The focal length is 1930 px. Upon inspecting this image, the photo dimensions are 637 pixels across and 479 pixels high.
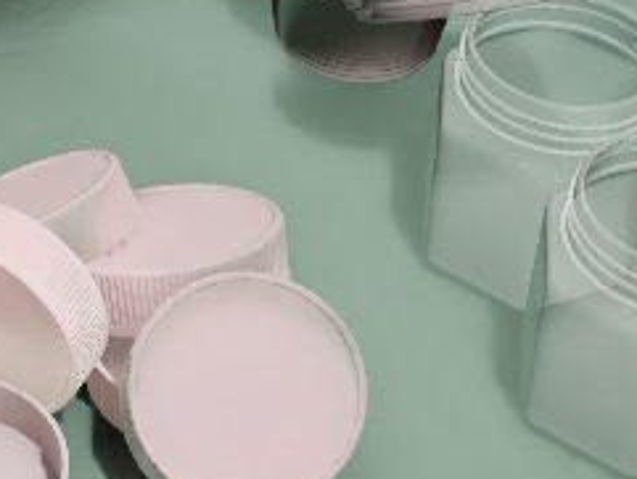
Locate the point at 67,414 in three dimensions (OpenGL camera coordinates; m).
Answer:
(-0.063, -0.044, -0.481)

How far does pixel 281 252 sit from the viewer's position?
1.606ft

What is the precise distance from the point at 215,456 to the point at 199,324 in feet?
0.103

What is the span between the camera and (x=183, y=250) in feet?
1.573

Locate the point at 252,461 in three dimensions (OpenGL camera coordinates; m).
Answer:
(-0.015, -0.052, -0.450)

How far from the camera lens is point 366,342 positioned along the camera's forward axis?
0.508 metres

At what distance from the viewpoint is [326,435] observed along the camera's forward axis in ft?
1.495

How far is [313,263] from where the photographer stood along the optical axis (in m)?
0.528

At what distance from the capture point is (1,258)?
0.439 metres

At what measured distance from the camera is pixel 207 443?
1.474 feet

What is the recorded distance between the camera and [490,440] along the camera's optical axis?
1.600ft

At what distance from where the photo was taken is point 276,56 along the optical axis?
59.2 cm

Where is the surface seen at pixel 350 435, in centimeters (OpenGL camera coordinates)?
(0.7, -4.6, -45.7)
